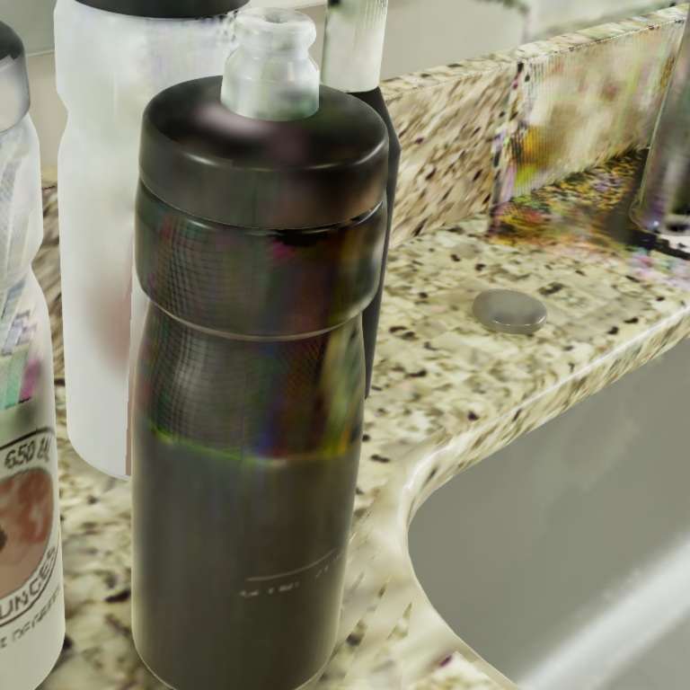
Q: How far off is pixel (544, 184) from whoever took this picture?
(A) 78.5 cm (B) 37.9 cm (C) 18.3 cm
A: A
Q: Does the camera see pixel (286, 60) from a shorter distance than pixel (566, 35)?
(A) Yes (B) No
A: A
Q: How far away does pixel (573, 301) sit from the point where this was shot?
(A) 65.8 cm (B) 96.5 cm (C) 141.5 cm
A: A
Q: Find the distance between pixel (573, 301) and pixel (91, 76).
(A) 18.2 cm (B) 34.5 cm (C) 65.3 cm
A: B
Q: Is distance camera to pixel (91, 76) smaller than 90 cm?
(A) No (B) Yes
A: B
Q: Is the distance from the camera to pixel (84, 47) smaller than the distance from the camera to pixel (28, 246)?
(A) Yes (B) No
A: B
Q: distance from pixel (566, 35) to pixel (84, 47)?
(A) 92.3 cm (B) 44.1 cm
A: B
Q: How far is pixel (286, 60) to pixel (28, 246)?
(A) 13.3 cm (B) 21.2 cm (C) 8.3 cm (D) 33.7 cm
A: C
